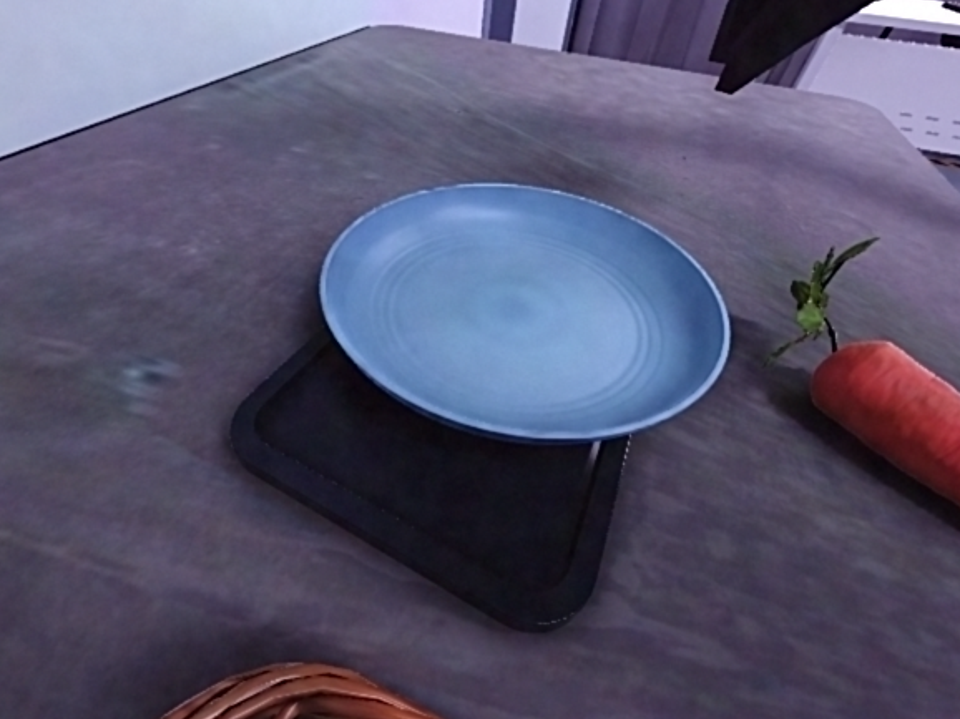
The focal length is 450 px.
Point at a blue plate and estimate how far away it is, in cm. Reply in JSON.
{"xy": [532, 322], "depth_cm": 24.0}
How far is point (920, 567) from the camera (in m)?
0.174
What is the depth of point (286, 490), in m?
0.174
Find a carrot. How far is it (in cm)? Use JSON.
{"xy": [915, 442], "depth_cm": 18.5}
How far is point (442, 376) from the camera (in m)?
0.210
